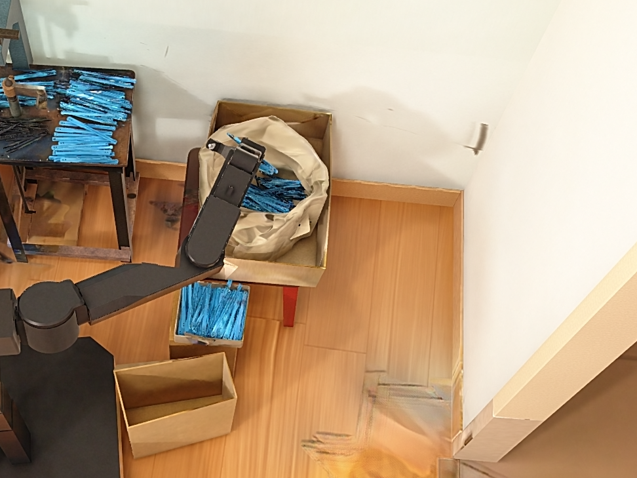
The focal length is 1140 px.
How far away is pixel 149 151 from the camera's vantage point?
11.500 feet

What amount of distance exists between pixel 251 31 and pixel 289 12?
0.132m

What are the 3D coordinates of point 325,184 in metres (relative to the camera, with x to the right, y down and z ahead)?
(0.018, -0.142, 2.988)

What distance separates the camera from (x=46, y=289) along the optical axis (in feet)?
7.956

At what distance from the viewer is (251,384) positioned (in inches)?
134.46

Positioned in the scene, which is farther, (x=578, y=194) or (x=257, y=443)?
(x=257, y=443)

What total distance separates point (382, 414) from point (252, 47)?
3.882ft

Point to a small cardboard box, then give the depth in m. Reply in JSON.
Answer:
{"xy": [186, 416], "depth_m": 3.004}

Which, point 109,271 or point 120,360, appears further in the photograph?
point 120,360

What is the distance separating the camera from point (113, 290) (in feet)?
8.082

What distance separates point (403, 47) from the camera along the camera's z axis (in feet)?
9.570

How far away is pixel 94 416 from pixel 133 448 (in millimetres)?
167

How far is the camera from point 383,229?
12.032ft

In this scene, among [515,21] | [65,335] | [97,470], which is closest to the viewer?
[65,335]

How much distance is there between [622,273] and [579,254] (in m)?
0.296

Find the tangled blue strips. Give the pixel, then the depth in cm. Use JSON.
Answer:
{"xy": [90, 117], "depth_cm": 295.2}

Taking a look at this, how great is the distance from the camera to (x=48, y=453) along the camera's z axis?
3.018m

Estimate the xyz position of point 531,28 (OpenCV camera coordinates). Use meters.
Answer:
(0.522, -0.516, 2.812)

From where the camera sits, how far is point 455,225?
12.008 ft
